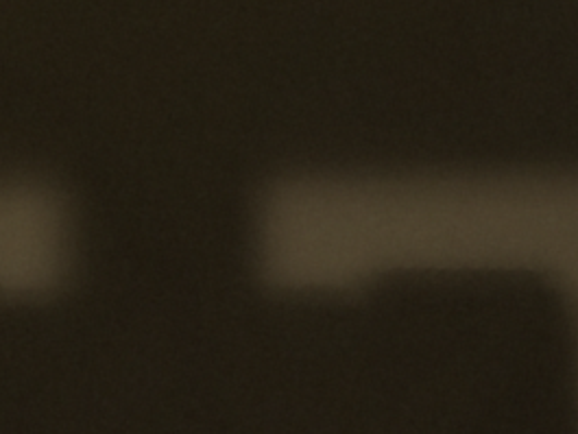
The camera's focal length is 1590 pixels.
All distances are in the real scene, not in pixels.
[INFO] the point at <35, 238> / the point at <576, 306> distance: 59 millimetres
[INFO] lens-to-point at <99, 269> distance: 173 millimetres
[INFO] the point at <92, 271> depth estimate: 173 millimetres
